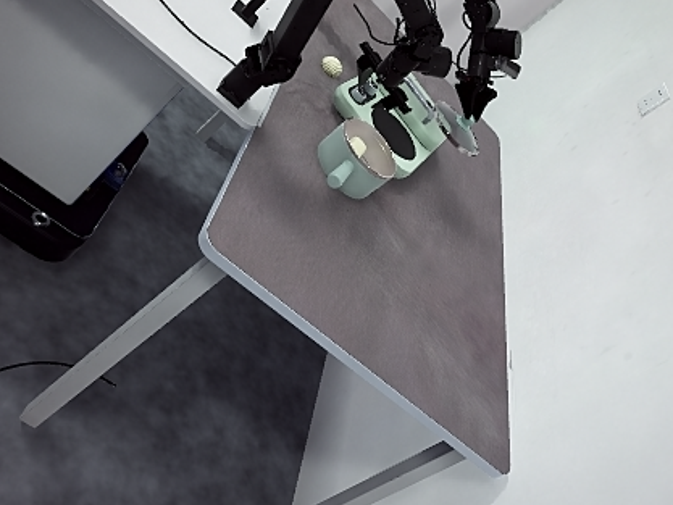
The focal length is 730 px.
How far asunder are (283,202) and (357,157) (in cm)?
20.8

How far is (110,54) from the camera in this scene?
1.557 meters

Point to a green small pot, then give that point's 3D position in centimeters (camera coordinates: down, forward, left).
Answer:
[336,165], at (-18.1, 154.0, -0.1)

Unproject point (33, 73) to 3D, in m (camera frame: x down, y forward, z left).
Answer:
(-0.376, 1.614, 0.633)

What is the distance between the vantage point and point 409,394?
4.460 ft

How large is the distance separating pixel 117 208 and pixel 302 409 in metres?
0.805

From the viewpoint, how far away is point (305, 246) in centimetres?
137.6

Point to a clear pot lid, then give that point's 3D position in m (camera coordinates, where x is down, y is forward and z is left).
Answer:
(468, 144), at (-0.253, 1.703, -0.311)

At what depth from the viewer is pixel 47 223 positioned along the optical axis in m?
1.790

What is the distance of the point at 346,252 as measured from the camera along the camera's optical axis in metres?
1.460

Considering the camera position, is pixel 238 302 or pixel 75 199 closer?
pixel 75 199

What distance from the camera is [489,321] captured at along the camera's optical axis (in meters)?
1.742

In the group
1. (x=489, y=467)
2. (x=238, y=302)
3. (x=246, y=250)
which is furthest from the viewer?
(x=238, y=302)

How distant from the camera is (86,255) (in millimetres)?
2011

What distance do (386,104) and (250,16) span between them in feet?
1.284

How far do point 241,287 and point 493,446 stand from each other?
3.684 ft

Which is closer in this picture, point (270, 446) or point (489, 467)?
point (489, 467)

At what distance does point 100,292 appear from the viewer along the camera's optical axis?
1.980 metres

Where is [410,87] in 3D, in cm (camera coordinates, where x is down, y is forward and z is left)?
(-40.7, 181.4, -18.5)
